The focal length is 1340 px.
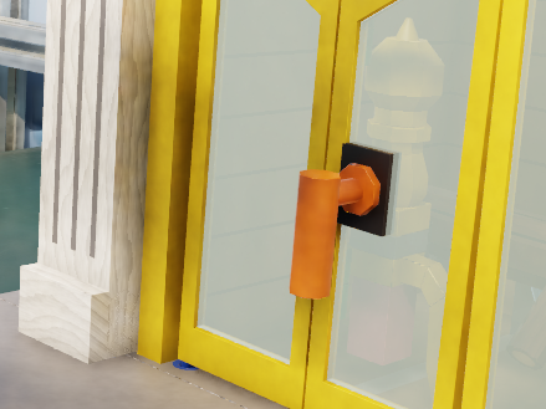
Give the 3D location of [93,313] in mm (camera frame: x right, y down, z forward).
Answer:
(-63, 39, 473)

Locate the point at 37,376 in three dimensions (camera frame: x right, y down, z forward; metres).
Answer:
(-0.081, 0.059, 0.462)

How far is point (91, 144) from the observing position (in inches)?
18.61

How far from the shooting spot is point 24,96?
1.009 m

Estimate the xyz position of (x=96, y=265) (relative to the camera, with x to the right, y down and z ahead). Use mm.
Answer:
(-63, 22, 479)

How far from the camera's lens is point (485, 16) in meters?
0.377

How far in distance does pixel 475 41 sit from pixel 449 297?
76 millimetres

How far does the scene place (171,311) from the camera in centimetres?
48.1

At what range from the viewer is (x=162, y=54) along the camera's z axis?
1.516 ft

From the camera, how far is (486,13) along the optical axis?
377mm

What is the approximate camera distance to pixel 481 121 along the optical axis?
1.256 ft

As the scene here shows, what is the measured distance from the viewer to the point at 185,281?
475mm

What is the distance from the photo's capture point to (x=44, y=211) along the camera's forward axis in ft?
1.630

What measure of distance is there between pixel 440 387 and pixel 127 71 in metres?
0.152
